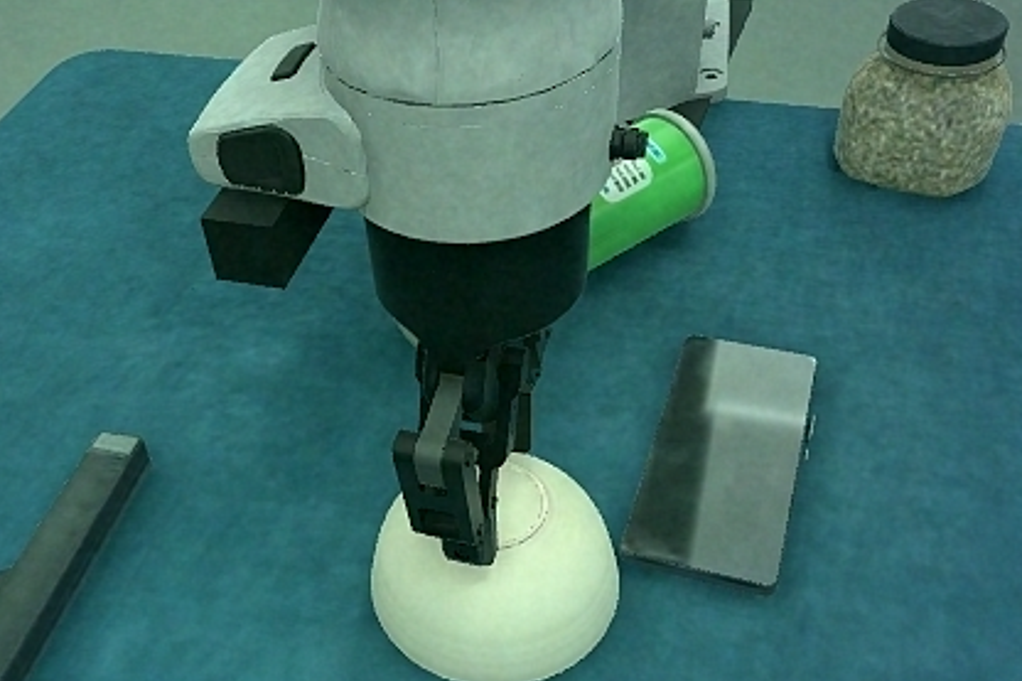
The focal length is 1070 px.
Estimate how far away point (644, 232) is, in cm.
63.4
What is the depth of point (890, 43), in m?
0.641
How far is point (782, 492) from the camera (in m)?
0.514
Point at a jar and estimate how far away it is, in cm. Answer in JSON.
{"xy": [917, 131], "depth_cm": 64.5}
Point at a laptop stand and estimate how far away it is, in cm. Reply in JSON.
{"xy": [57, 566], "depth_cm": 51.0}
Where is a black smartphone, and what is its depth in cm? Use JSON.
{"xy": [745, 465], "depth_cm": 52.8}
